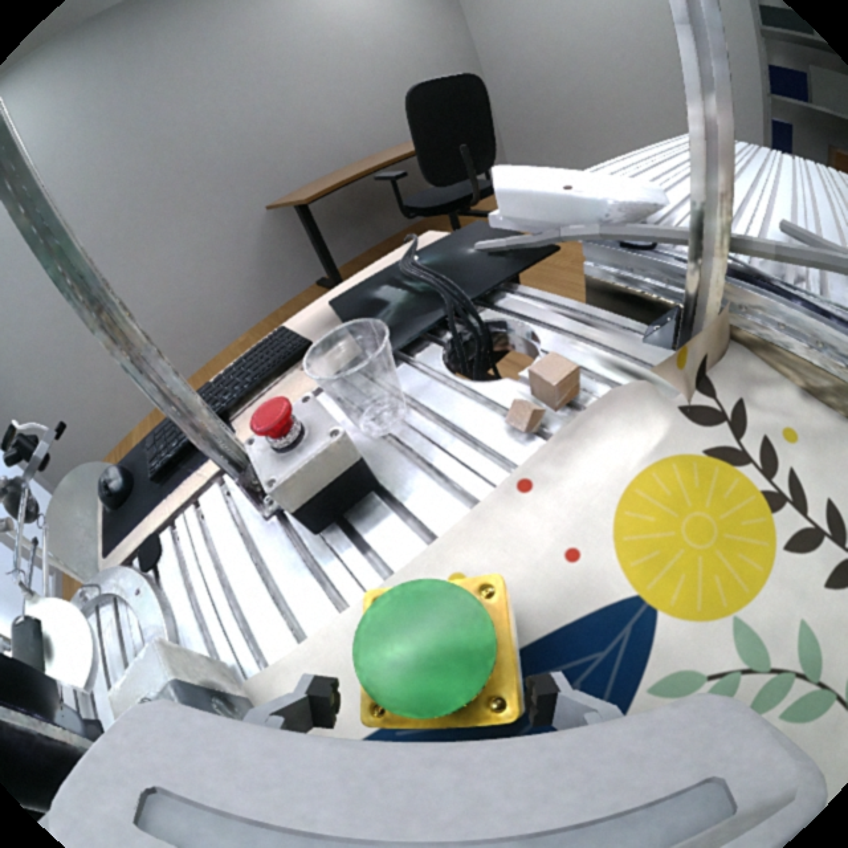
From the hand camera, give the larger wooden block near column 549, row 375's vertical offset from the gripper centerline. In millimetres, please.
157 millimetres up
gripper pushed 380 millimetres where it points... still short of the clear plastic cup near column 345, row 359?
no
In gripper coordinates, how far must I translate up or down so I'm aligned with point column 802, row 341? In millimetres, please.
185 millimetres up
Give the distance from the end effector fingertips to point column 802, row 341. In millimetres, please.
370 millimetres
